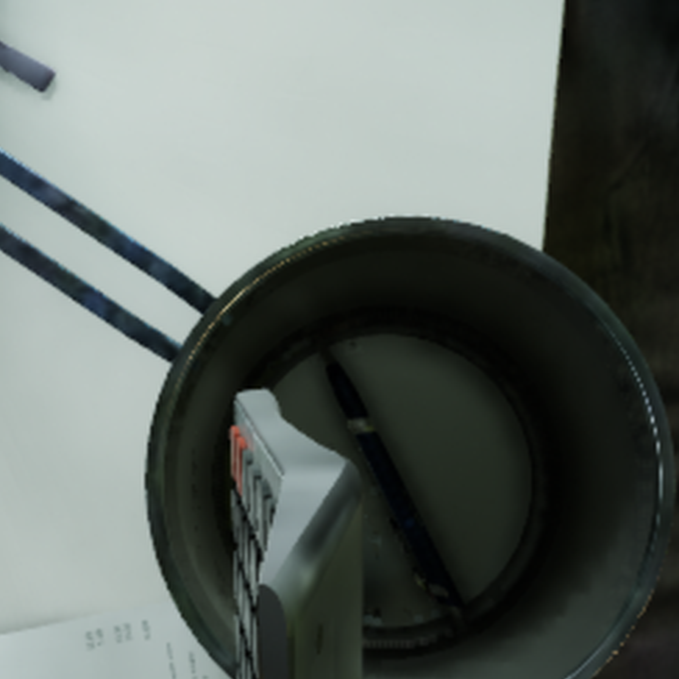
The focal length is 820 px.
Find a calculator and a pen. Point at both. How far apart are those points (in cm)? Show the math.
Calculator: pixel (318, 666), depth: about 11.3 cm
Pen: pixel (438, 591), depth: about 35.3 cm
Difference in the image plane: about 6.1 cm
Depth difference = 35.3 - 11.3 = 24.0 cm
Distance = sqrt(difference in the image plane^2 + depth difference^2) = sqrt(6.1^2 + 24.0^2) = 24.8 cm
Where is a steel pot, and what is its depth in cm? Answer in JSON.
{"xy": [513, 354], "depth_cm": 36.4}
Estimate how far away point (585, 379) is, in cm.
31.2
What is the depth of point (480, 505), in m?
0.369
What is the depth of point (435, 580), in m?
0.354
